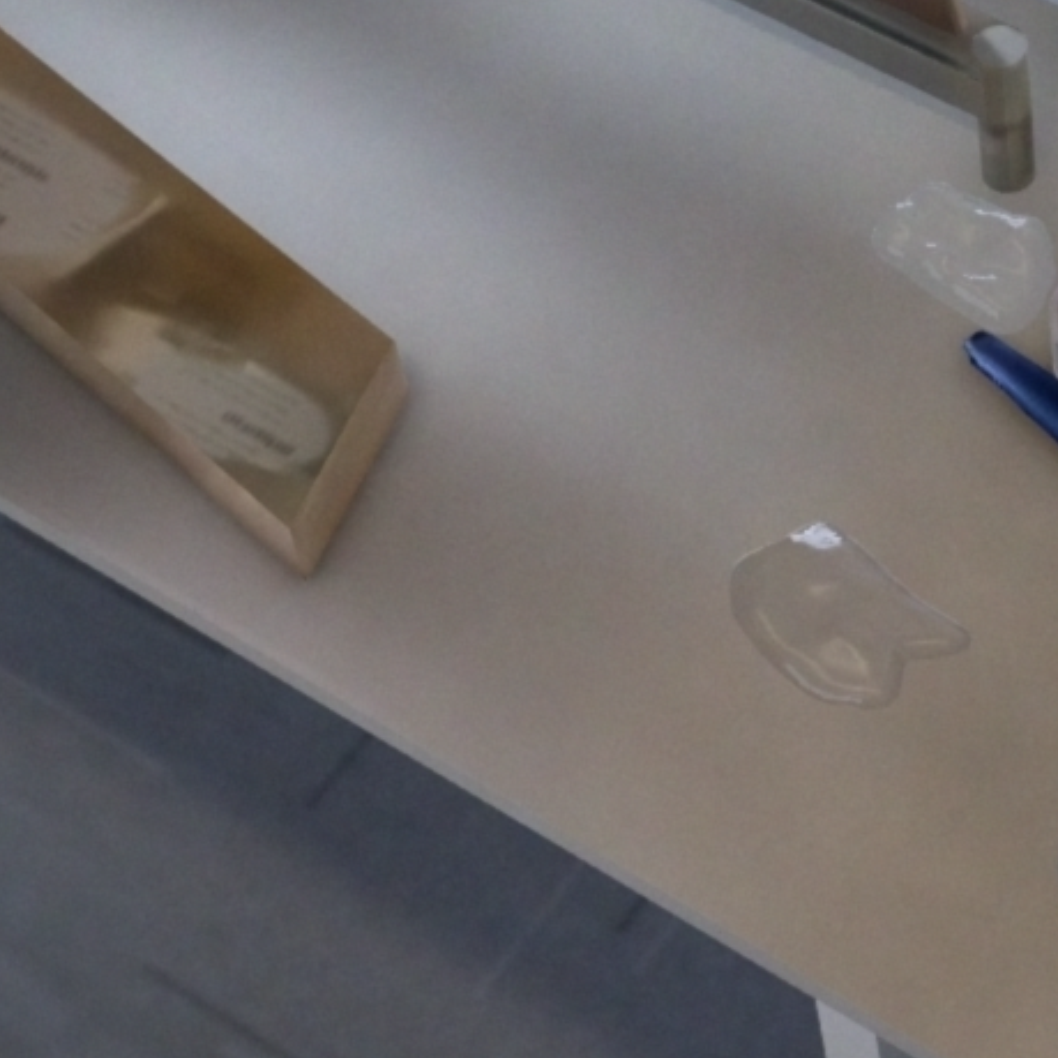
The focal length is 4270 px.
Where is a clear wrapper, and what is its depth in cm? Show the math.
Pixel: (955, 252)
Edge pixels: (897, 205), (1046, 294)
Span in the image = sqrt((1046 - 897)**2 + (294 - 205)**2) = 174 px
Actual span ~ 12.3 cm
Distance from the camera = focal length * actual span / span in the image = 4270 * 12.3 / 174 = 301.8 cm
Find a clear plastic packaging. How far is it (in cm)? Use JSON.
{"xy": [789, 582], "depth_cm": 281.5}
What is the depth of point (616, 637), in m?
2.823
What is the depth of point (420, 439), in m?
2.934
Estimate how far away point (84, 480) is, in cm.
294.5
